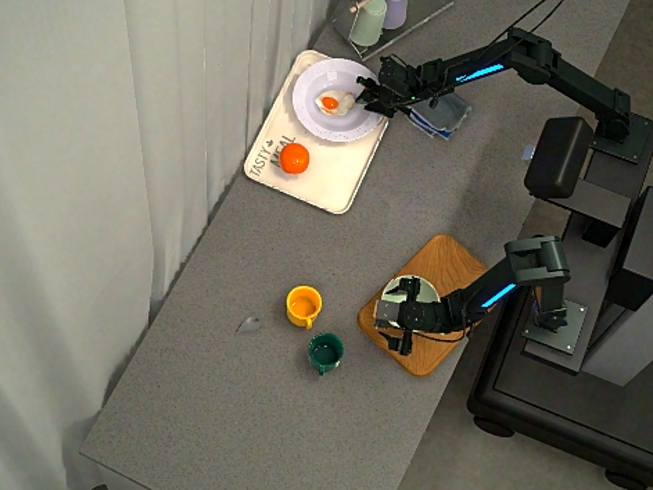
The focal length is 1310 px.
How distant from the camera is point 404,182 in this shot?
3151 millimetres

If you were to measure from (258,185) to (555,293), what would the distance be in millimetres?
812

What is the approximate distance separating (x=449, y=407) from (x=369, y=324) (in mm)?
879

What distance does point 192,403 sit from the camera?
291.4 centimetres

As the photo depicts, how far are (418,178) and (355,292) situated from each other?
1.091ft

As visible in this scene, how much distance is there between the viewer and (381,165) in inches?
124.48

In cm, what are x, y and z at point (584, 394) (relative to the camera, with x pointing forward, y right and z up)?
(355.7, 70.2, -40.8)

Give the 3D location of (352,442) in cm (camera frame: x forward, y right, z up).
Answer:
(291.2, 5.9, -43.9)

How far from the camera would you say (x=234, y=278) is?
9.936ft

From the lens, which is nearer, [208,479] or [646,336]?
[208,479]

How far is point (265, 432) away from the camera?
2904 mm

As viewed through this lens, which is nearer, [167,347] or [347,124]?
[167,347]

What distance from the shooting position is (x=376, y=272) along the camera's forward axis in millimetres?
3061

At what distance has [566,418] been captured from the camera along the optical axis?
353.2cm

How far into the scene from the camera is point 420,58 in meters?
3.277

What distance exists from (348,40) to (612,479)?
1.459 metres

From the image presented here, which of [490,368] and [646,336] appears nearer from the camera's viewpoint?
[646,336]

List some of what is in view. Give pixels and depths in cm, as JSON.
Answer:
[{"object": "yellow mug", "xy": [300, 310], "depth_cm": 300.8}, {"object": "fried egg", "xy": [343, 103], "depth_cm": 319.6}, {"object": "plate", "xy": [309, 113], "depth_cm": 317.0}, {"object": "orange", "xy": [289, 156], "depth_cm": 307.1}, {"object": "cup rack", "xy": [427, 7], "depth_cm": 331.6}, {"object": "dark green mug", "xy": [319, 346], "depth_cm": 297.9}]
